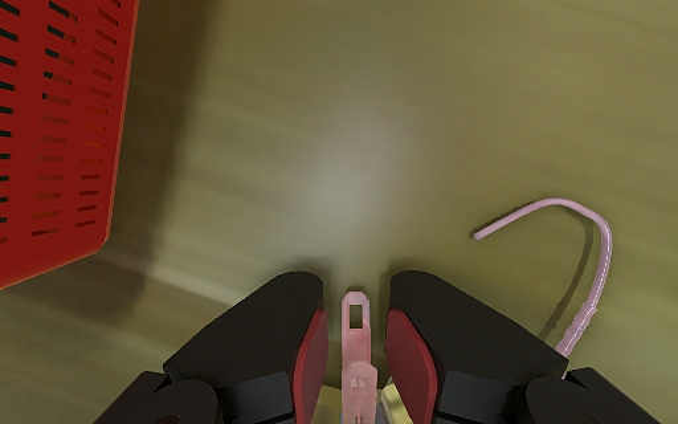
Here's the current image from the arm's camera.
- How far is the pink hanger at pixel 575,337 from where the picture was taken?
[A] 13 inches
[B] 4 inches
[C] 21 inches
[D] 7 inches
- B
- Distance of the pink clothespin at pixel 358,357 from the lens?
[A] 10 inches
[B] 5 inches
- B
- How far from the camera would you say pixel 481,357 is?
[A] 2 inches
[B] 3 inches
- B
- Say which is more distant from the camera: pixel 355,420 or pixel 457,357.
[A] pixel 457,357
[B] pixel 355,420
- B
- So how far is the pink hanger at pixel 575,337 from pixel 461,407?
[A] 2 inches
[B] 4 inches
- B
